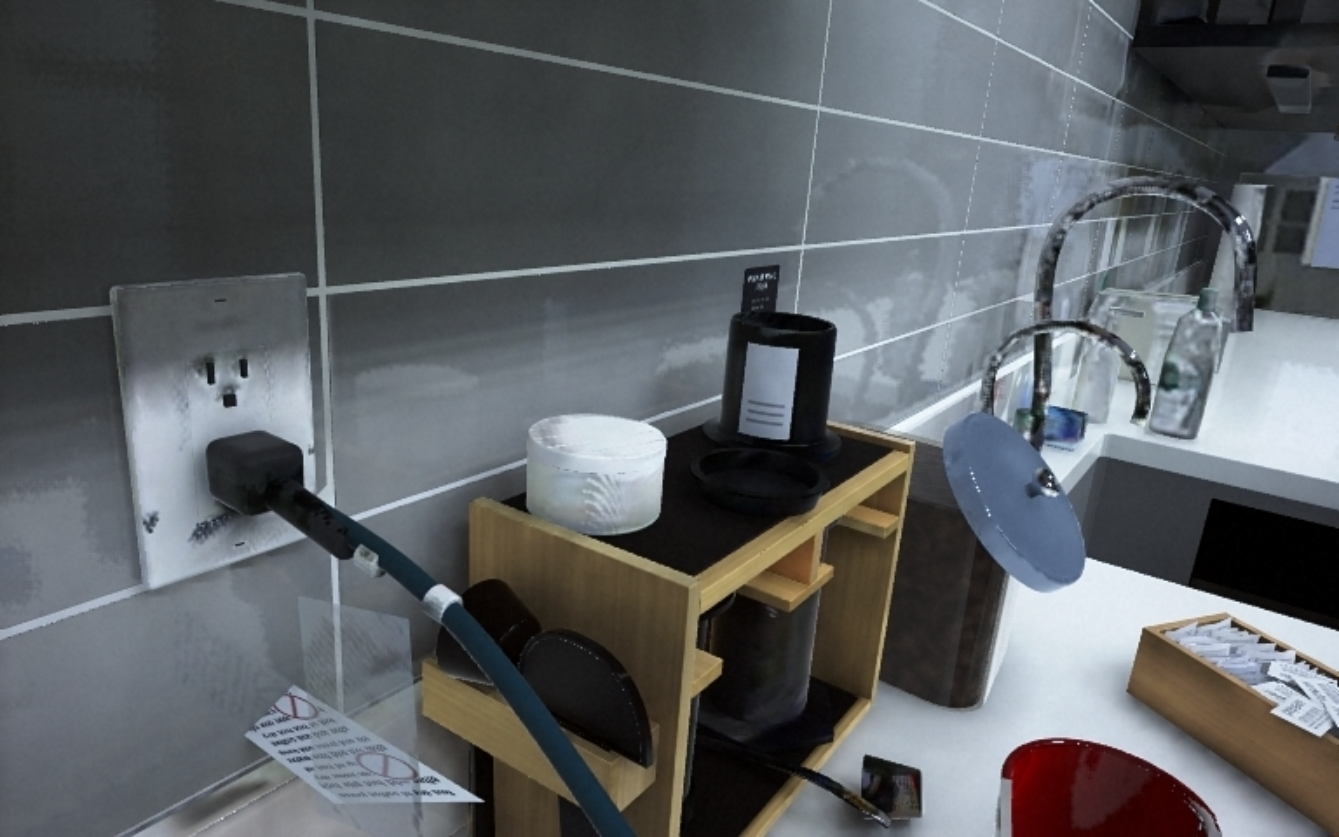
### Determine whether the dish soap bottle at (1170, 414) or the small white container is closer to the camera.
The small white container

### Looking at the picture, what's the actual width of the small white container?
63 mm

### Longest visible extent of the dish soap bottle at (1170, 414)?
228 mm

